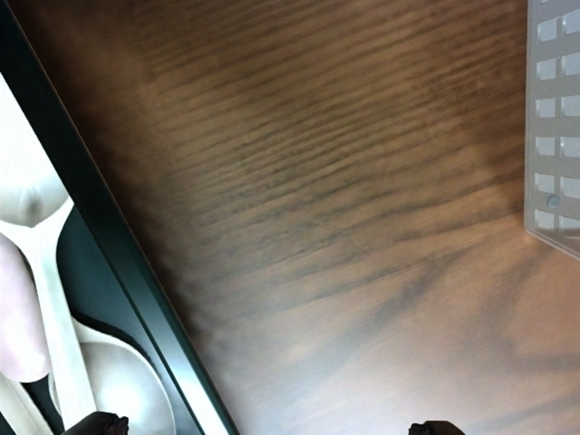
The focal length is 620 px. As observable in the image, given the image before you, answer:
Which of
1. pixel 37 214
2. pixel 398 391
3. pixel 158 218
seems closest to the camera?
pixel 37 214

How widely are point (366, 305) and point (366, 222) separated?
33 millimetres

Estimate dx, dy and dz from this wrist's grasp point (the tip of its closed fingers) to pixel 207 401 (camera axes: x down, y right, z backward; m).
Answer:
(0.008, -0.016, -0.052)

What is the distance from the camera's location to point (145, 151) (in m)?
0.223

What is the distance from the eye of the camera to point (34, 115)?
0.134 metres

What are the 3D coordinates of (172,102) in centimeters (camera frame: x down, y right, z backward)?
(-4.1, -4.2, -22.2)

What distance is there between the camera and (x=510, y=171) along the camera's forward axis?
0.792ft

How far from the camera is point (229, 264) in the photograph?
0.233 m

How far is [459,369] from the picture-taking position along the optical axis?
250mm

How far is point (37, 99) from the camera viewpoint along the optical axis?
13.4 cm

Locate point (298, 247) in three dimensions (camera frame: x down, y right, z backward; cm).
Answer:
(1.1, 0.3, -23.5)

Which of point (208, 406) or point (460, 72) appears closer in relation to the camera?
point (208, 406)

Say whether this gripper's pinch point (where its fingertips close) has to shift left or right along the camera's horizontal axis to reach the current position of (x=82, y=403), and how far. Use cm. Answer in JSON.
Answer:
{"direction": "left", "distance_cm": 6.5}

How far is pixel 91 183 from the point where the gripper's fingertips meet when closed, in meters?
0.072

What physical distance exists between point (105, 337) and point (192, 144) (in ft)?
0.246

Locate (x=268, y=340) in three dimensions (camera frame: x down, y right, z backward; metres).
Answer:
(0.047, -0.008, -0.238)

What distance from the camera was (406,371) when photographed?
247 mm

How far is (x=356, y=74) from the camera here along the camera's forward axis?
0.752ft

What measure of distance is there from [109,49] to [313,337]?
12.9 centimetres

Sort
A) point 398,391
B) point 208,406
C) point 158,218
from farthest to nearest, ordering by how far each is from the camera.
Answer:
point 398,391
point 158,218
point 208,406

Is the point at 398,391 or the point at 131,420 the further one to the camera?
the point at 398,391

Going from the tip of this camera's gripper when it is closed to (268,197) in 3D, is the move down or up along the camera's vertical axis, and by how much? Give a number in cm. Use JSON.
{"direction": "up", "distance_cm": 4.3}

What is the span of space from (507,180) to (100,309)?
0.527 ft

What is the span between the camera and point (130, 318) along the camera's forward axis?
226 mm

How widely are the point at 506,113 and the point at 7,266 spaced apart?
18.7 cm

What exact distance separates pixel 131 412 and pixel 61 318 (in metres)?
0.044
